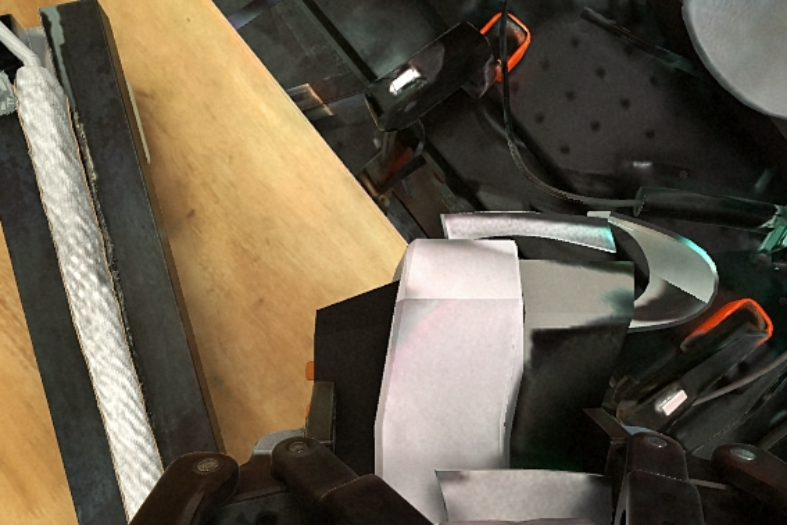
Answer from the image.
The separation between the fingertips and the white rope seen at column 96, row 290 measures 16.2 cm.
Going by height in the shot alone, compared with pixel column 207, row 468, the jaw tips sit higher.
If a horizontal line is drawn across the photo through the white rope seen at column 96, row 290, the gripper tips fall below it.
